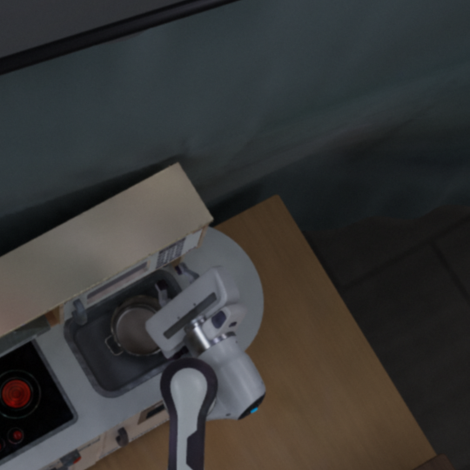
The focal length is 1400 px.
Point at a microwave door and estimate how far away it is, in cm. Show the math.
Position in the image: (77, 307)
Endpoints: (63, 319), (197, 245)
Apparent span = √((197 - 63)² + (319 - 245)²) = 153 px
True span ≈ 27.0 cm
Distance from the camera = focal length × true span / apparent span = 1400 × 27.0 / 153 = 247.1 cm
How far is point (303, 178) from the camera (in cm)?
351.1
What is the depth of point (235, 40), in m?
1.975
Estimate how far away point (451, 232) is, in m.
4.078
